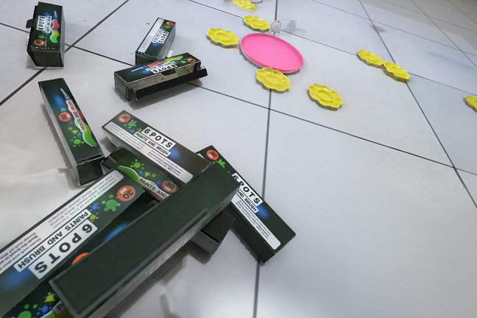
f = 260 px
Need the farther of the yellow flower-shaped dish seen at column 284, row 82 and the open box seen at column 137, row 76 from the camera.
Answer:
The yellow flower-shaped dish
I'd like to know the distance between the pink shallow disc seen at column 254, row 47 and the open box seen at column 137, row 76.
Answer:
14.4 in
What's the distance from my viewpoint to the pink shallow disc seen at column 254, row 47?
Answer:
25.8 in
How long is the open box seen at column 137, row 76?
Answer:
6.7 in
